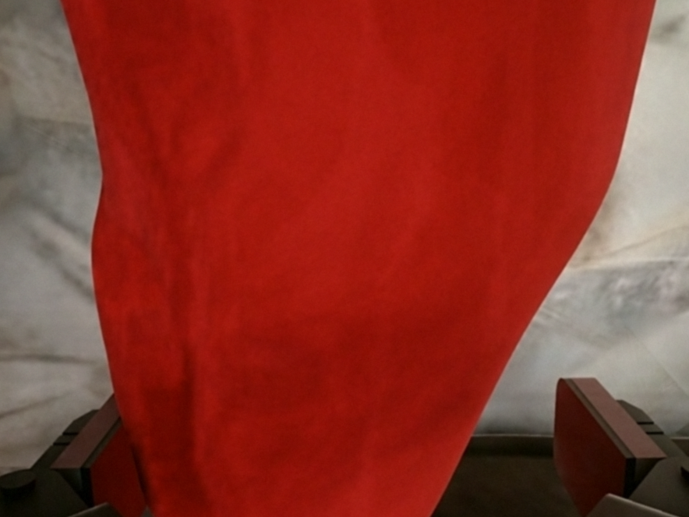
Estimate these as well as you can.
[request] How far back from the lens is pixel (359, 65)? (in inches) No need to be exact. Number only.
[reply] 4
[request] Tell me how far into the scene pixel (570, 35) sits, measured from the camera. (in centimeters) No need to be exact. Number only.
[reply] 11
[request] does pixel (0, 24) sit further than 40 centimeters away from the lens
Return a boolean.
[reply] True
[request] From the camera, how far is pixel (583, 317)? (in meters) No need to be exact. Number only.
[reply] 0.84
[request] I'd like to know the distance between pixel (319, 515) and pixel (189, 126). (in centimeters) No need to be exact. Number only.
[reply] 8
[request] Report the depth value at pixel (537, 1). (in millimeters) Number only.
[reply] 104
